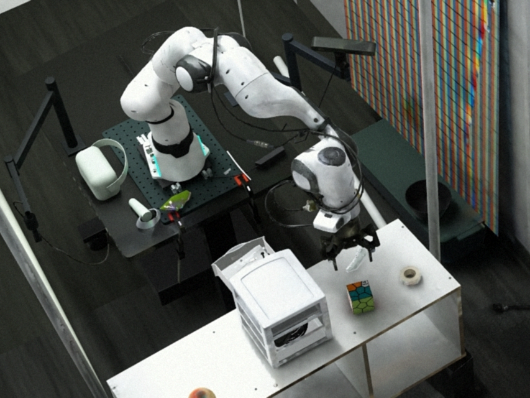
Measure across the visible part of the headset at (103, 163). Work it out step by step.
Physical span ≈ 16.6 cm
Endpoints: (92, 144), (119, 190)
Span in the image = √((119 - 92)² + (190 - 144)²) = 53 px
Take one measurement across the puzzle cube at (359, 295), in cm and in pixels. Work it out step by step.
Physical span ≈ 8.0 cm
Endpoints: (356, 282), (364, 312)
Span in the image = √((364 - 356)² + (312 - 282)²) = 31 px
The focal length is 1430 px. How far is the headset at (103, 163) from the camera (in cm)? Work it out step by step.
Depth = focal length × physical span / span in the image = 1430 × 16.6 / 53 = 447.9 cm
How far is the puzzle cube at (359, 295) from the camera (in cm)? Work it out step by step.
Depth = focal length × physical span / span in the image = 1430 × 8.0 / 31 = 369.0 cm
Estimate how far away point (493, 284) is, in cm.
475.8
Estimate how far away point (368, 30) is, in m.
4.905
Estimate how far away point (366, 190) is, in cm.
512.3
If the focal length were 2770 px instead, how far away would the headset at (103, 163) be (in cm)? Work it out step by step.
Depth = focal length × physical span / span in the image = 2770 × 16.6 / 53 = 867.6 cm
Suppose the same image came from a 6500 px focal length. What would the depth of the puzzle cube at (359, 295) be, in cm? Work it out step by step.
Depth = focal length × physical span / span in the image = 6500 × 8.0 / 31 = 1677.4 cm
